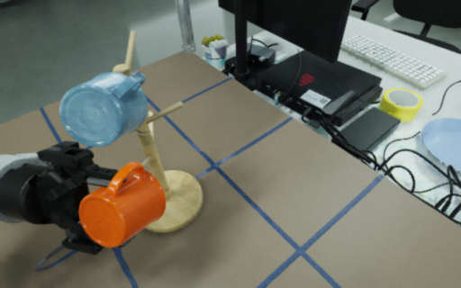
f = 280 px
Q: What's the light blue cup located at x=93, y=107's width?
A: 9.4 cm
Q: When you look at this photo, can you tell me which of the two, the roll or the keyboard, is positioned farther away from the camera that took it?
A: The keyboard
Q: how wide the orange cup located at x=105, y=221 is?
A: 6.3 cm
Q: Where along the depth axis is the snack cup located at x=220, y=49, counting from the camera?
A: 96.8 cm
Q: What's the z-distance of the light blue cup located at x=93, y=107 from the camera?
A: 28.3 cm
